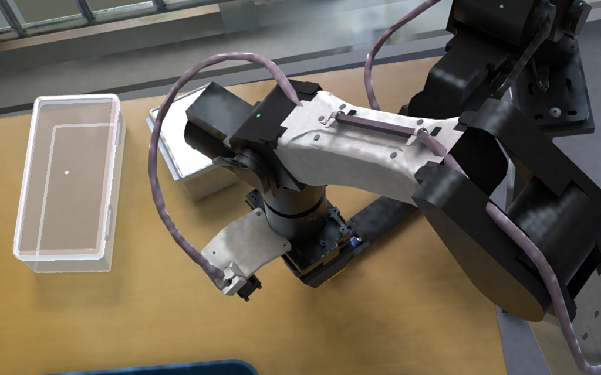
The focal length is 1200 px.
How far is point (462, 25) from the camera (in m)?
1.101
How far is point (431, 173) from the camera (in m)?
0.787
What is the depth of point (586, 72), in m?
2.167
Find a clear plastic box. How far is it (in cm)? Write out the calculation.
Location: (60, 184)
Endpoints: (60, 272), (79, 94)
Span in pixels = √((79 - 60)² + (272 - 94)²) = 179 px
True span ≈ 19.4 cm
Depth = focal length × true span / span in pixels = 1200 × 19.4 / 179 = 130.1 cm
